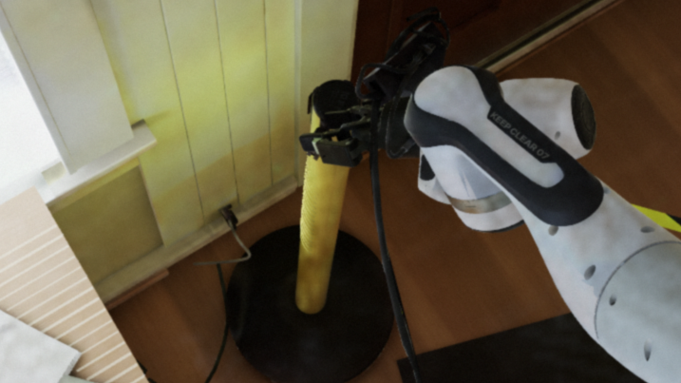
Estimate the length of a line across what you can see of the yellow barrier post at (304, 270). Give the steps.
Physical size: about 33.0 cm
Edge pixels: (257, 241), (392, 326)
Apparent size = sqrt((392 - 257)^2 + (326 - 241)^2) = 160 px
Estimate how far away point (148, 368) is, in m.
2.42
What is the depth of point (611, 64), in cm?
266.4
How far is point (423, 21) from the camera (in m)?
1.30
